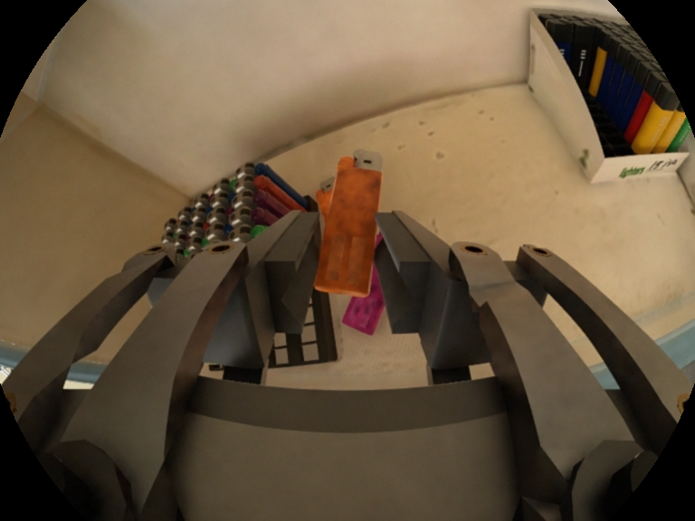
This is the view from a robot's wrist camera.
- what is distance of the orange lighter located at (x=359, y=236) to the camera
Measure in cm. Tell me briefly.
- The orange lighter located at (x=359, y=236) has a depth from the camera of 11.0 centimetres.
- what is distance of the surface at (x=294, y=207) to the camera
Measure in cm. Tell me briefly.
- The surface at (x=294, y=207) has a depth from the camera of 18.7 centimetres.
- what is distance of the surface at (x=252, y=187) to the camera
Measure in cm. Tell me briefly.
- The surface at (x=252, y=187) has a depth from the camera of 15.7 centimetres.
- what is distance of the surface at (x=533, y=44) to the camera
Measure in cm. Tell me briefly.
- The surface at (x=533, y=44) has a depth from the camera of 11.7 centimetres.
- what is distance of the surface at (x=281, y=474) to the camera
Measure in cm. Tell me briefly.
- The surface at (x=281, y=474) has a depth from the camera of 1.4 centimetres.
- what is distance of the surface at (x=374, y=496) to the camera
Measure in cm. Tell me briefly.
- The surface at (x=374, y=496) has a depth from the camera of 1.3 centimetres.
